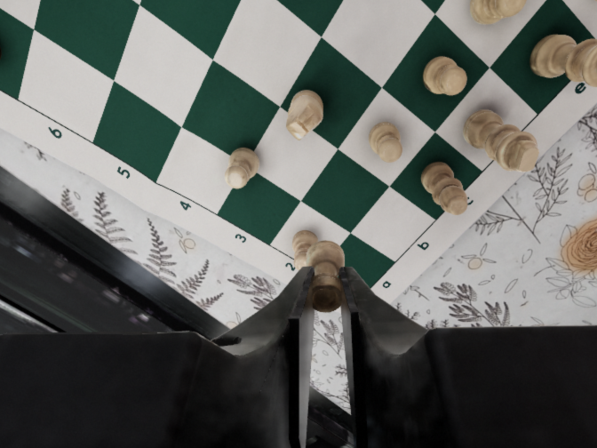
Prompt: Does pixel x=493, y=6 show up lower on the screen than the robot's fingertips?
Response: no

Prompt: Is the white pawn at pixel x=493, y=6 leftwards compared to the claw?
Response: no

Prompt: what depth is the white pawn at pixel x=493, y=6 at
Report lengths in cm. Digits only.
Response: 14.7

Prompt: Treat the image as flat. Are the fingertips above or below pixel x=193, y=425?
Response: above

